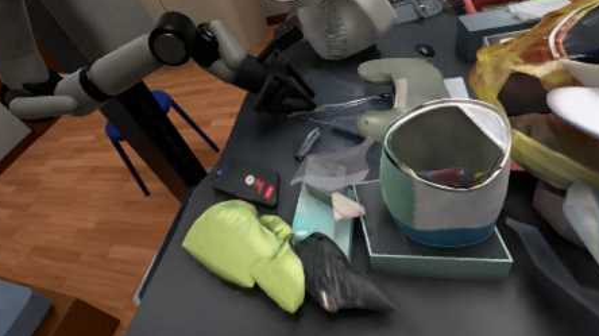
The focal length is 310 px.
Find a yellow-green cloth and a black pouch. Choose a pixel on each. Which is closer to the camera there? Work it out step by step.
Yellow-green cloth: at (223, 238), depth: about 38.5 cm
Black pouch: at (324, 259), depth: about 32.5 cm
Compare the depths: 32.5 < 38.5
Answer: black pouch
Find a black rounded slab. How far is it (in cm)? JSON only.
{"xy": [225, 182], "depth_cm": 48.1}
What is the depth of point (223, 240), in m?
0.382
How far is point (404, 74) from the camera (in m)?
0.444
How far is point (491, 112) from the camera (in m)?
0.259
